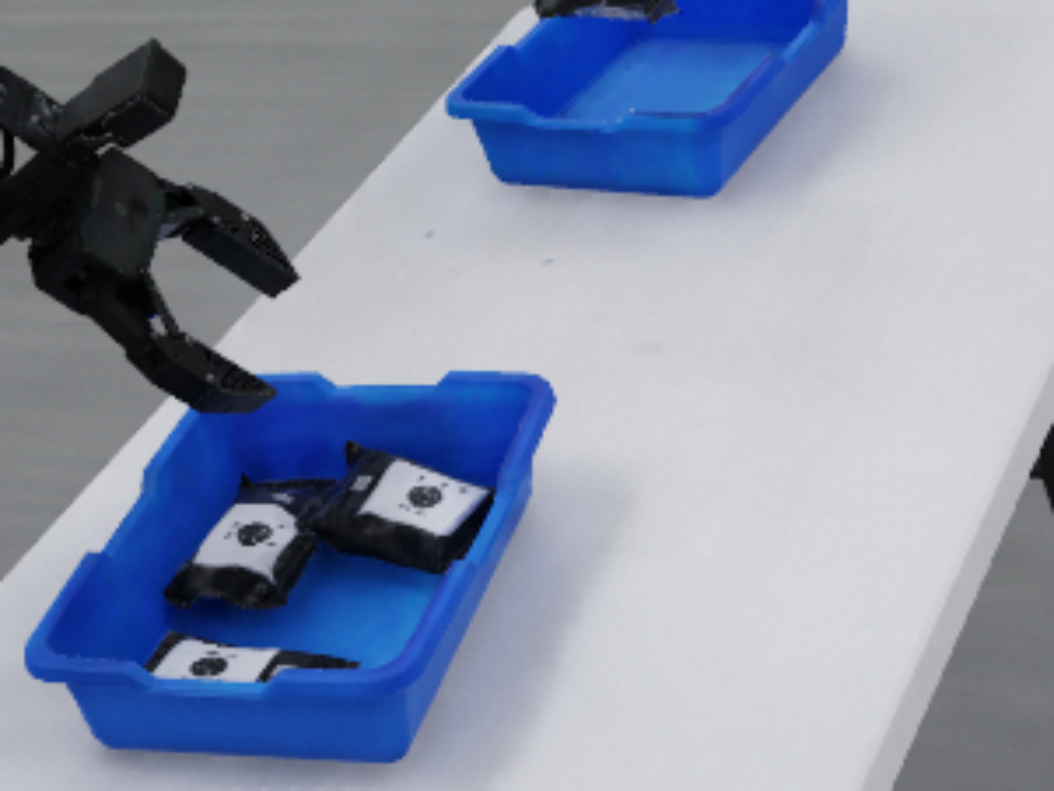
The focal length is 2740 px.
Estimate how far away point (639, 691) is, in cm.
153.2
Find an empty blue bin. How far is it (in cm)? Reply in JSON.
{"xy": [688, 138], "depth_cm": 199.2}
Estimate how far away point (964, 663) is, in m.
2.746
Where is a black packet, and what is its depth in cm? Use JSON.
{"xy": [264, 551], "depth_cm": 166.1}
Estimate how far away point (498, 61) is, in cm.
213.0
